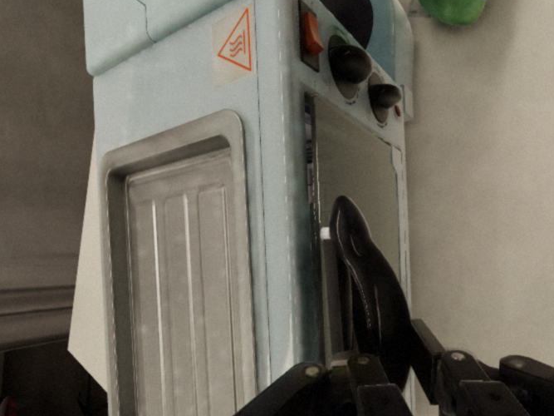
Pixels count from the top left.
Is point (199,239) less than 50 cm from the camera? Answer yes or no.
yes

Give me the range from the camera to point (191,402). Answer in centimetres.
Roughly 21.3 cm from the viewpoint.

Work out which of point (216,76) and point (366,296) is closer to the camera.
I'd say point (366,296).

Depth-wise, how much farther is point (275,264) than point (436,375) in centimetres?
Point (275,264) is 5.0 cm farther back.

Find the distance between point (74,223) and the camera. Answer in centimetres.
About 103.7 cm from the camera.

